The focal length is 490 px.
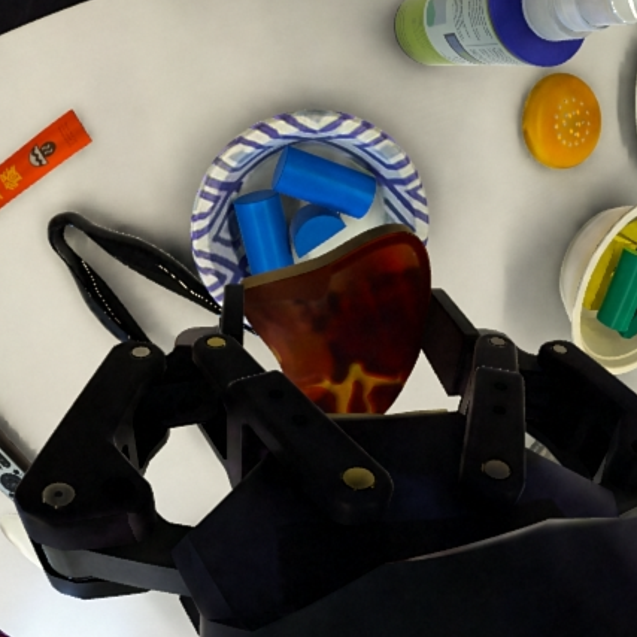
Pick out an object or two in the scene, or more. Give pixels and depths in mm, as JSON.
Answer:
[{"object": "toy bun", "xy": [569, 108], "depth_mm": 293}, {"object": "green cylinder", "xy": [621, 291], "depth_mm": 327}]

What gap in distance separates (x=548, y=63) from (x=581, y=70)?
0.188 m

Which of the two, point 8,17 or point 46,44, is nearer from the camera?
point 46,44

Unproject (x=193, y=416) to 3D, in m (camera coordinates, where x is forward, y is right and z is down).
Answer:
(0.121, -0.031, 0.026)

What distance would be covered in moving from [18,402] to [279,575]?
394mm

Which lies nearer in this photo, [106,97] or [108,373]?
[108,373]

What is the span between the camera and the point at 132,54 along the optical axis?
0.256 m

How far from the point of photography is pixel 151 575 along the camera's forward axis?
0.072 metres

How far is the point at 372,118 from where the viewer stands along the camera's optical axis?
11.79 inches

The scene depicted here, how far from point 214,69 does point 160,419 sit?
0.778 ft

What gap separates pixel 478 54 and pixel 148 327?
0.284 metres

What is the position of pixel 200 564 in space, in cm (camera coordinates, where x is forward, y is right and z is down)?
(6.7, -1.7, 3.8)

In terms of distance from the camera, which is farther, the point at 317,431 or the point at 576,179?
the point at 576,179

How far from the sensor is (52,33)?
23.9cm

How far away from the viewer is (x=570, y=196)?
34.9 cm

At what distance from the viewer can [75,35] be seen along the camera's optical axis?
9.56 inches

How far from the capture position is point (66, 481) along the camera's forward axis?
0.238 feet

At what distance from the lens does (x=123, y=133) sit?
0.279 meters
